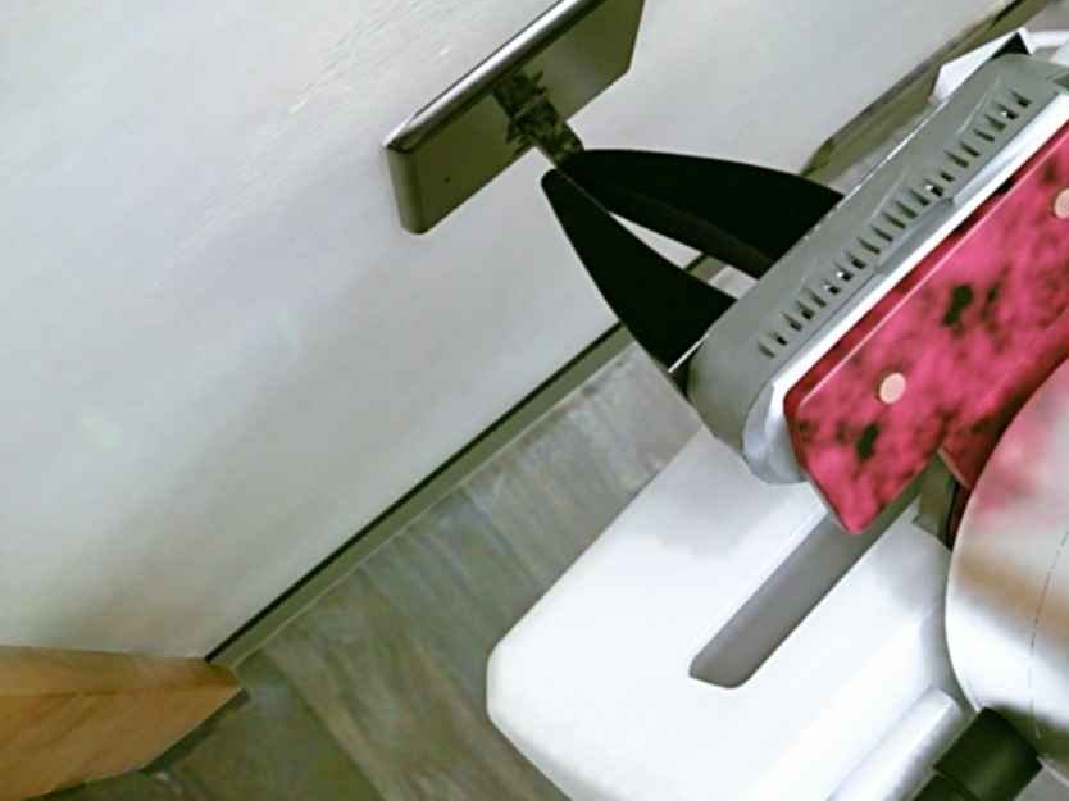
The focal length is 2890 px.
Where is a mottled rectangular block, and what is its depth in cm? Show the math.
Pixel: (536, 119)
Endpoints: (529, 109), (569, 157)
Span in the image = √((569 − 529)² + (157 − 109)²) = 62 px
Actual span ≈ 1.4 cm
Distance = focal length × actual span ÷ span in the image = 2890 × 1.4 ÷ 62 = 65.3 cm
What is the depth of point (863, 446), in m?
0.472
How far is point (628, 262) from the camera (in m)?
0.597
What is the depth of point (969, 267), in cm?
47.1
